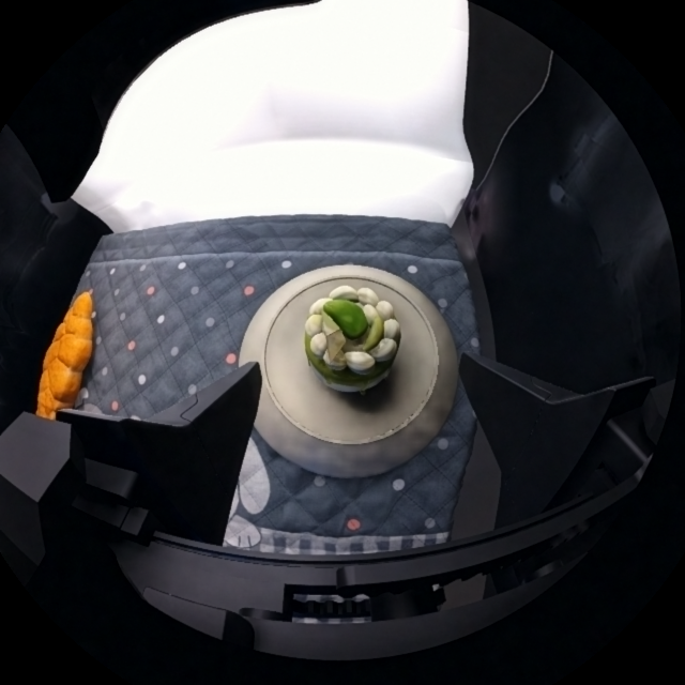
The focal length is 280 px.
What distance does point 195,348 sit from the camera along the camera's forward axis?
0.242 meters

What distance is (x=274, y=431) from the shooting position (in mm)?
204

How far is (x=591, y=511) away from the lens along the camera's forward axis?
28 millimetres

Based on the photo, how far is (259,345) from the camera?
0.219 metres

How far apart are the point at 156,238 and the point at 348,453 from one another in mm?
351

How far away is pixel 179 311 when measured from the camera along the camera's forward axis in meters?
0.255

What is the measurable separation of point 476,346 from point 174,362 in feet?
0.964

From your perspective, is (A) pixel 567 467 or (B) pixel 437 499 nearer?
(A) pixel 567 467

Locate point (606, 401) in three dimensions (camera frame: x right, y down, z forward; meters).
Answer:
(0.060, 0.013, 0.041)

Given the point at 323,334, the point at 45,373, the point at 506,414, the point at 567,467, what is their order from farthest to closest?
the point at 45,373, the point at 323,334, the point at 506,414, the point at 567,467

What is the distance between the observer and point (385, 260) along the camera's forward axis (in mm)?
276

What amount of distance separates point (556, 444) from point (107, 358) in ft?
1.229

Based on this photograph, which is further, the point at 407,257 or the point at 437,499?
the point at 407,257

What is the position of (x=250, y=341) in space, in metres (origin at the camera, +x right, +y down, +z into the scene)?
(-0.079, 0.000, 0.229)

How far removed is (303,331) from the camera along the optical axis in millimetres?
221

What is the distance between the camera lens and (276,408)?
200 mm

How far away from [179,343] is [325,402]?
0.162 m
